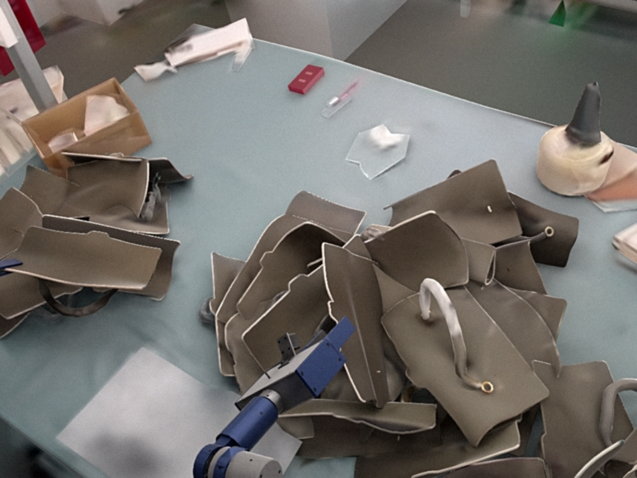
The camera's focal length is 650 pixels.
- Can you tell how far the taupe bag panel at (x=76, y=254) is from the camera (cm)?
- 127.6 cm
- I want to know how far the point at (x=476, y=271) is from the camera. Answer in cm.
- 117.0 cm
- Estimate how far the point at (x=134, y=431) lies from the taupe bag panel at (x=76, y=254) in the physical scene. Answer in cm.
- 36.4 cm
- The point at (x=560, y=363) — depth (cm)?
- 102.5 cm
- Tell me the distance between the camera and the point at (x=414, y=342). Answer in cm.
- 109.7 cm
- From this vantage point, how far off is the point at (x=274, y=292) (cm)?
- 126.1 cm
